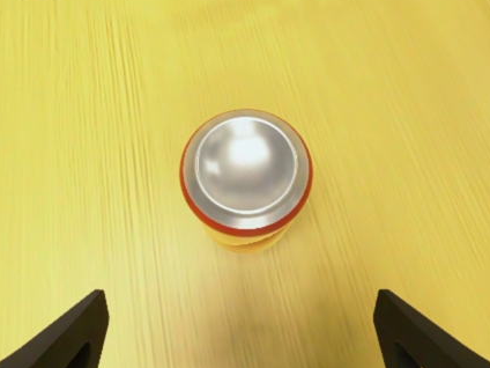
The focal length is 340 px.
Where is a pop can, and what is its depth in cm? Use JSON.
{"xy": [259, 192], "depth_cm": 16.0}
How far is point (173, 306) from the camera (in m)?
0.242
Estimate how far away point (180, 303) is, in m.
0.243
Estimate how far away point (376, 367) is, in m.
0.228
